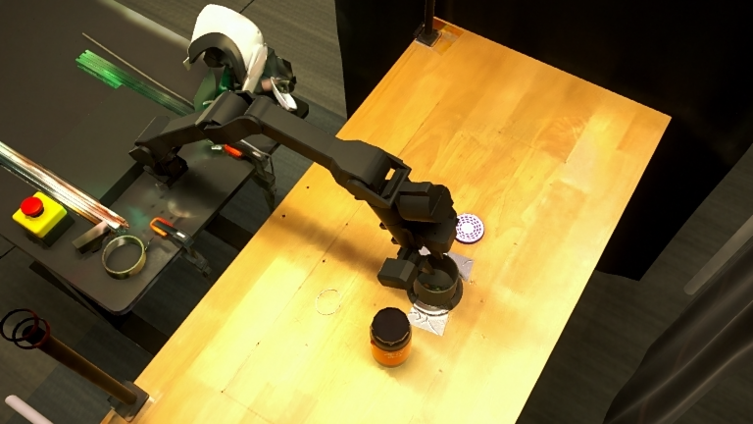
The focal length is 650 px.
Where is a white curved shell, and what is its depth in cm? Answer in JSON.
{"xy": [253, 57], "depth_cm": 133.4}
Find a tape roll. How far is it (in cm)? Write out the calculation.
Position in the image: (132, 239)
Opposite edges: (107, 273), (141, 240)
Size in the image = sqrt((141 - 107)^2 + (273 - 240)^2) = 47 px
Actual size: about 8.7 cm
Depth = focal length * actual size / size in the image = 650 * 8.7 / 47 = 120.3 cm
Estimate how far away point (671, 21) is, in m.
1.273
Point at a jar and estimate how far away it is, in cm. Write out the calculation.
Position in the image: (392, 327)
Opposite edges: (369, 337), (411, 337)
Size in the image = 411 - 369 = 42 px
Actual size: about 6.8 cm
Depth = focal length * actual size / size in the image = 650 * 6.8 / 42 = 105.2 cm
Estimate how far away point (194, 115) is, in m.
1.108
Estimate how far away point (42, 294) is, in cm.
216.9
